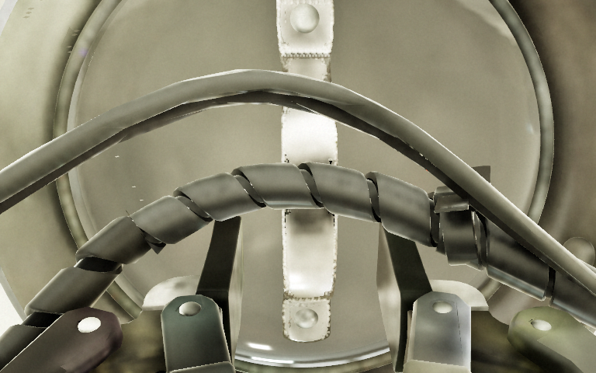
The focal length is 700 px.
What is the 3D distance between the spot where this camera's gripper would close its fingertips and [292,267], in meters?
0.019

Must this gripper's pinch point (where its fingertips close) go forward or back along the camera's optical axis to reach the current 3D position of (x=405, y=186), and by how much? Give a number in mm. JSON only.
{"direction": "back", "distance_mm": 39}

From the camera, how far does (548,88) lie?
227 mm

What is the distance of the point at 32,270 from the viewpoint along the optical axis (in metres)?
0.230

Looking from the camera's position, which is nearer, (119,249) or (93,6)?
(119,249)

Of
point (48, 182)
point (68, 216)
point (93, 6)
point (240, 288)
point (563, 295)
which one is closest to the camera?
point (48, 182)

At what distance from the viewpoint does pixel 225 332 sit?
15.3 centimetres

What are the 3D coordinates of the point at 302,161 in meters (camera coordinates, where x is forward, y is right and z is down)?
(0.193, 0.001, -0.007)

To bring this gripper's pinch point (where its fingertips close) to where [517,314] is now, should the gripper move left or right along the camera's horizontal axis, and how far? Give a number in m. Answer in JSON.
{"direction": "right", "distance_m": 0.040}

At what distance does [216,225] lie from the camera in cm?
17.6

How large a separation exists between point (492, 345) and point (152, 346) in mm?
67

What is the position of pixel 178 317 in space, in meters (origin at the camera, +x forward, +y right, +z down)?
(0.139, -0.024, 0.026)

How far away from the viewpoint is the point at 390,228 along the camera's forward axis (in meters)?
0.150

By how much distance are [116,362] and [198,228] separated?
3.3 cm

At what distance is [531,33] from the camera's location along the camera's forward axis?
0.743 ft

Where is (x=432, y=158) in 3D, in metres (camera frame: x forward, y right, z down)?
(0.137, 0.026, -0.005)

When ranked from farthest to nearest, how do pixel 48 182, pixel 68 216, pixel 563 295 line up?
pixel 68 216 → pixel 563 295 → pixel 48 182

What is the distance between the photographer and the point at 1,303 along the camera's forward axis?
31.3 cm

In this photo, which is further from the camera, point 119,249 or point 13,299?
point 13,299

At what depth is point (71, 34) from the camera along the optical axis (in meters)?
0.220

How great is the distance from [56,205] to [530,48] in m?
0.164

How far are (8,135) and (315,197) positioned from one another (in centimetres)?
11.4

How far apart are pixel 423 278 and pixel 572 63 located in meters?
0.108

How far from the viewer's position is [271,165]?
0.153m

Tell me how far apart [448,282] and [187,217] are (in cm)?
6.0

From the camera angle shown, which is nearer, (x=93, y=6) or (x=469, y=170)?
(x=469, y=170)

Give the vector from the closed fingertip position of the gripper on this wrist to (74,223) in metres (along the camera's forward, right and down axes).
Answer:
(0.052, -0.080, -0.003)
